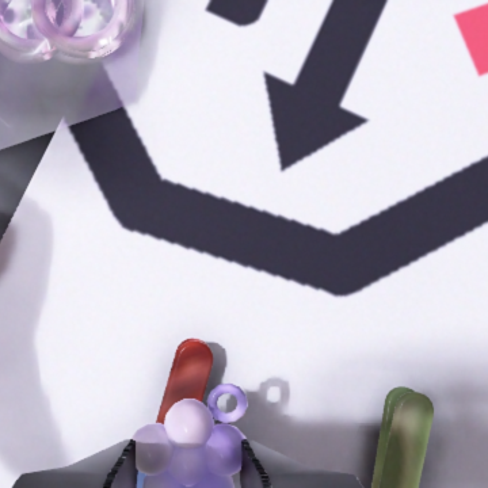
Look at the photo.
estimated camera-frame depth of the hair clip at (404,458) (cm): 13
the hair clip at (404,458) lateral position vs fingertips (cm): right by 5
